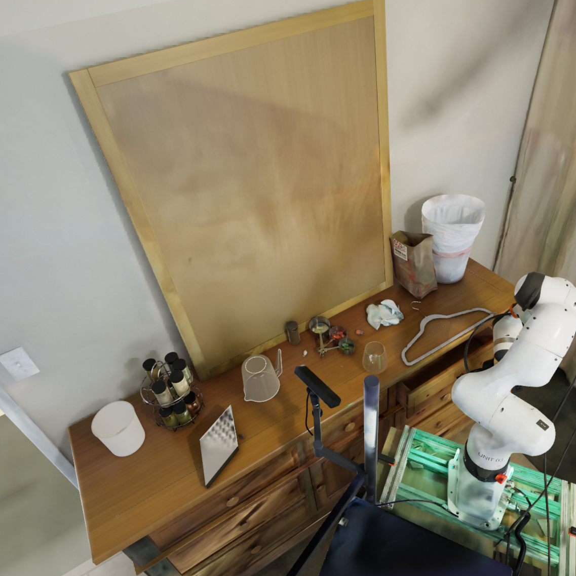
[request] Please report the distance between the lens and the brown paper bag located at <414, 255>. In cm, please.
[reply] 169
[request] How far does the framed rectangular board located at <276, 205> lie from the point of view of this shot? In cm, please.
[reply] 144
[request] Roughly how far is the drawer located at <230, 554> from the framed rectangular board located at <276, 205> in the actual scene? In cm, please.
[reply] 135
[request] Depth estimate for the plastic tub located at <111, 432>, please. In cm, please.
[reply] 153
[request] Can you tell me which is farther away, the spot at <108, 465> or the metal measuring cups located at <319, 319>?
[reply] metal measuring cups located at <319, 319>
[request] Need depth of the spot at <418, 384> from the camera. In cm, please.
[reply] 182
[request] In this photo, does the thin rectangular slab located at <219, 449> lie less than 220 cm from the point the shot was taken from? Write 1 for yes and 0 for no.
[reply] 1
[request] How far into the scene is the white coat hanger located at <424, 320>, counting from the camera? In cm, please.
[reply] 174
